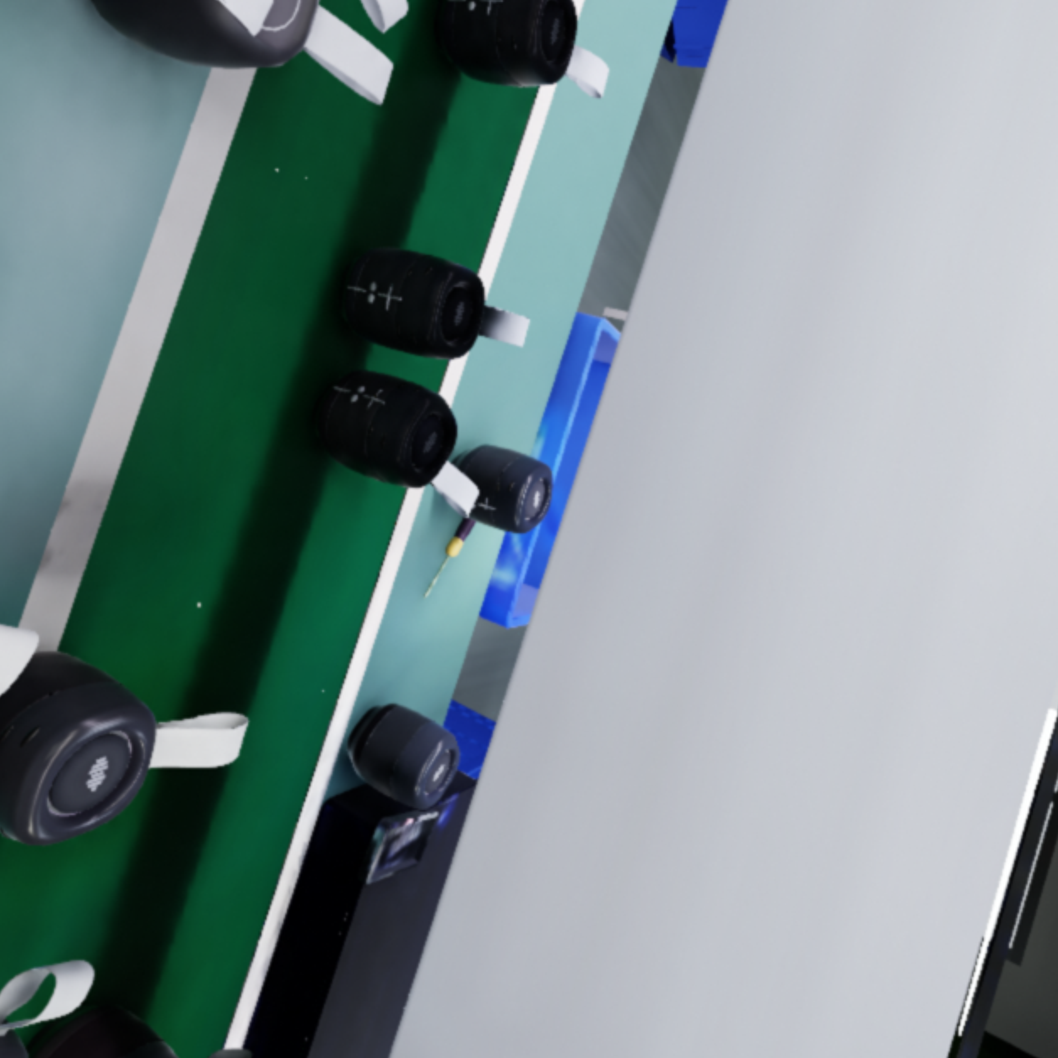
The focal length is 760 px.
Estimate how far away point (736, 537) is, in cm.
56.7
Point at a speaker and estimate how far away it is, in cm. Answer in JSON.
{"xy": [424, 771], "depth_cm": 106.3}
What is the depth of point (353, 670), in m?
1.090
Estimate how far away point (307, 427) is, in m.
0.884
